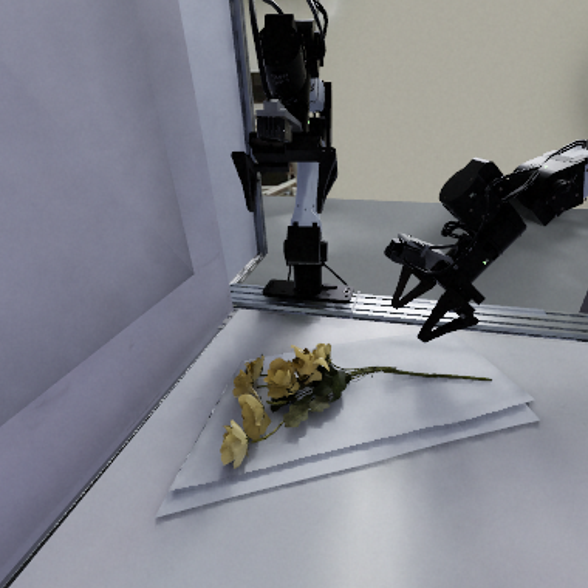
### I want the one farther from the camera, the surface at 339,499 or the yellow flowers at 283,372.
The yellow flowers at 283,372.

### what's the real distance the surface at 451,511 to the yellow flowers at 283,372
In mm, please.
Roughly 280 millimeters.

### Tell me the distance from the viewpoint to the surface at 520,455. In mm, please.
I'd say 447 millimeters.

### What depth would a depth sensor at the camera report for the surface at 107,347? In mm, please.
501 millimeters from the camera.

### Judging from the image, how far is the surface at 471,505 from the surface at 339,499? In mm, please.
About 154 millimeters, straight-line.

